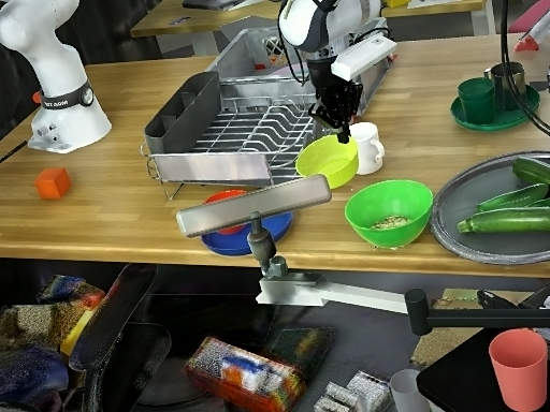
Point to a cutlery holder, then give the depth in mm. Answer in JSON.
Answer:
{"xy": [198, 113], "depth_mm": 2072}

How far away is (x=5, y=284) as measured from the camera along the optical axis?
2644mm

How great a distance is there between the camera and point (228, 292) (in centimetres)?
274.1

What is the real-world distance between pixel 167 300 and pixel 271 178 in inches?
38.22

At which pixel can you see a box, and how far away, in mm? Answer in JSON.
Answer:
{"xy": [239, 379], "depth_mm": 2316}

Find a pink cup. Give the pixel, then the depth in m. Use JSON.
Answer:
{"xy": [506, 350], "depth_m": 1.292}

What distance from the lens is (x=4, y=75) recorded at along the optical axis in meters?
2.62

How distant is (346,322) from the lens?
2496mm

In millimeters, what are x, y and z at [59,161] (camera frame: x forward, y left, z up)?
(2313, 529, 109)

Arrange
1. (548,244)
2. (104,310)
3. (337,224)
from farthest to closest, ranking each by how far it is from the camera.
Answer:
1. (104,310)
2. (337,224)
3. (548,244)

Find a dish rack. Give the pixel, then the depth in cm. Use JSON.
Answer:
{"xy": [283, 93], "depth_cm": 212.2}

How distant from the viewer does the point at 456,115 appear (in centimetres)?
200.4

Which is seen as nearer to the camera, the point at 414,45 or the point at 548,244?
the point at 548,244

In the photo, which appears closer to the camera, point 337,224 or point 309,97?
point 337,224

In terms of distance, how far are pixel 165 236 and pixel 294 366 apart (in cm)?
63.6

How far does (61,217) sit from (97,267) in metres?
0.96

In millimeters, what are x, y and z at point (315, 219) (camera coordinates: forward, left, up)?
(1810, -77, -26)

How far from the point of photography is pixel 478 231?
5.344 feet

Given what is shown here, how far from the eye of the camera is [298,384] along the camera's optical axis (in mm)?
2273

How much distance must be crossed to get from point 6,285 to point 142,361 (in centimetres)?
75.7

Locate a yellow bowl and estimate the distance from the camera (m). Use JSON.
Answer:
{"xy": [317, 156], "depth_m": 1.764}

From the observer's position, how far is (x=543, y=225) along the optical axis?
157.6 cm
